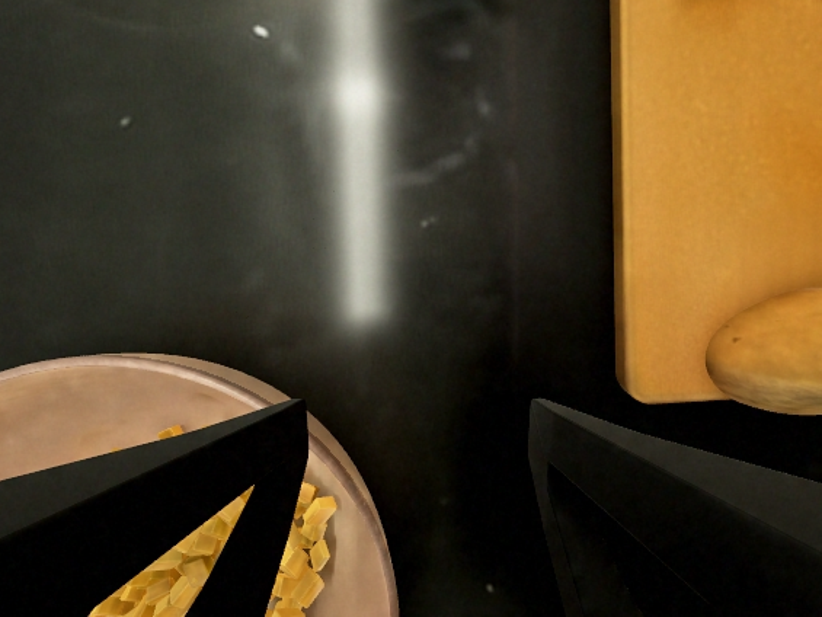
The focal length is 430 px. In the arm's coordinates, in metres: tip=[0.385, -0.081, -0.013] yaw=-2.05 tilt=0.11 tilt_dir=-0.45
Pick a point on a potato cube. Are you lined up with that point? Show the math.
Potato cube: at (192, 566)
Spot straight below the gripper: (423, 329)
Offset right in the picture: about -0.082 m
Offset up in the picture: about -0.077 m
Picture right, in the arm's axes = (cos(yaw), sin(yaw)) = (cos(-2.05), sin(-2.05)) = (-0.461, -0.887)
Picture up, in the arm's axes = (-sin(yaw), cos(yaw)) = (0.887, -0.461)
Move = offset right * picture right + offset up * picture up = -0.082 * (-0.461, -0.887) + (-0.077) * (0.887, -0.461) = (-0.030, 0.108) m
Goal = tip + move = (0.385, -0.081) + (-0.030, 0.108) = (0.355, 0.027) m
Length of the move = sqrt((-0.030)^2 + 0.108^2) = 0.112 m
Lined up (within 0.02 m)? 0.112 >= 0.02, so no
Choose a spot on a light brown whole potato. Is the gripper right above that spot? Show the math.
Light brown whole potato: at (811, 341)
Spot straight below the gripper: (423, 329)
Offset right in the picture: about 0.130 m
Offset up in the picture: about 0.004 m
Picture right, in the arm's axes = (cos(yaw), sin(yaw)) = (cos(-2.05), sin(-2.05)) = (-0.461, -0.887)
Picture up, in the arm's axes = (-sin(yaw), cos(yaw)) = (0.887, -0.461)
Move = offset right * picture right + offset up * picture up = 0.130 * (-0.461, -0.887) + 0.004 * (0.887, -0.461) = (-0.056, -0.117) m
Goal = tip + move = (0.385, -0.081) + (-0.056, -0.117) = (0.329, -0.198) m
Length of the move = sqrt((-0.056)^2 + (-0.117)^2) = 0.130 m
Lined up (within 0.02 m)? 0.130 >= 0.02, so no
